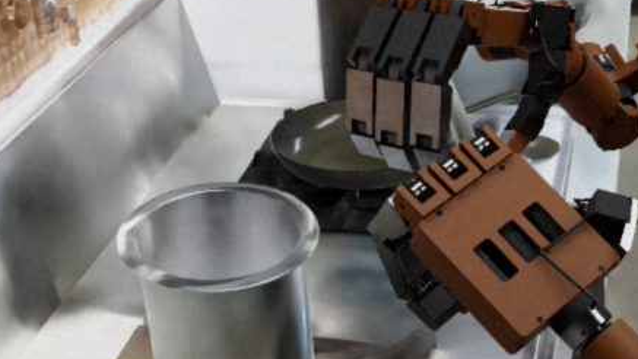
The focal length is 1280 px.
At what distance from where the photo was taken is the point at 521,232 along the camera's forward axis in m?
1.047

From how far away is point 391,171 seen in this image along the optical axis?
1799mm

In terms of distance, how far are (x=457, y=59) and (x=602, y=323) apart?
0.314m

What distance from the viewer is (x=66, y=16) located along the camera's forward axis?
1660 millimetres

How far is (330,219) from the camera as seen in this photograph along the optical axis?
183.0 cm

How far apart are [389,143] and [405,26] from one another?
0.371ft

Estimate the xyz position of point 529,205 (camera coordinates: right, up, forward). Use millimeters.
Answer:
(169, -21, 1022)

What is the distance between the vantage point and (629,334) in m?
0.969

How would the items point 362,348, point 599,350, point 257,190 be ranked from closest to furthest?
1. point 599,350
2. point 257,190
3. point 362,348

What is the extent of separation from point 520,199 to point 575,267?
72mm

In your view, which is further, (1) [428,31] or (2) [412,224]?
(1) [428,31]

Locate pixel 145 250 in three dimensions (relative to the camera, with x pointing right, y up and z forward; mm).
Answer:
(-179, -73, 1340)

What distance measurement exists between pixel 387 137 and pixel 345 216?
57.9 cm

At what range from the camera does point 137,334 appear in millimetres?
1582

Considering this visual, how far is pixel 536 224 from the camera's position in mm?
1025

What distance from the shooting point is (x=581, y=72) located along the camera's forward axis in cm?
157.0

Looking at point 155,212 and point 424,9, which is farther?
point 155,212
